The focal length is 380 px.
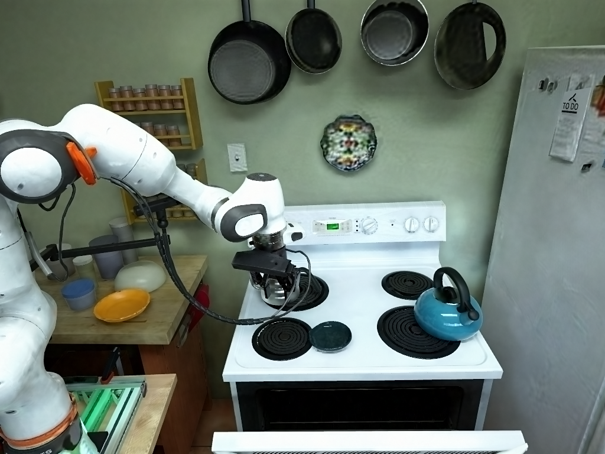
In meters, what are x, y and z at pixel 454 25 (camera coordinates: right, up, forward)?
(0.518, 0.687, 1.309)

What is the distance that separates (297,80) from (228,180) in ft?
1.57

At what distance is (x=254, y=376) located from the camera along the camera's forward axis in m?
1.05

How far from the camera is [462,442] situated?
36.28 inches

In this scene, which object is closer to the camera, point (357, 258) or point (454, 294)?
point (454, 294)

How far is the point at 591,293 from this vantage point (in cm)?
99.0

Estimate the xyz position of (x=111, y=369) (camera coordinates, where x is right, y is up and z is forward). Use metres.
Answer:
(-0.516, -0.384, 1.038)

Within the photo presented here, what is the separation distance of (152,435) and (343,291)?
2.439ft

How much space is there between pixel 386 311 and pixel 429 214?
42.8 cm

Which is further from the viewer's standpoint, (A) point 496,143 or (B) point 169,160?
(A) point 496,143

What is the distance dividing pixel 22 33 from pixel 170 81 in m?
0.53

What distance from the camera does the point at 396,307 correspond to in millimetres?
1286

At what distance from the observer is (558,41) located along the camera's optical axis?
1.34 m

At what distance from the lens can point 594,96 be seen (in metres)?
0.96

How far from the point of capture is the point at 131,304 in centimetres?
136.9

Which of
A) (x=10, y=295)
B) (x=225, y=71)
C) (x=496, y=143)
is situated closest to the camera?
(x=10, y=295)

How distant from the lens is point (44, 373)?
25.94 inches
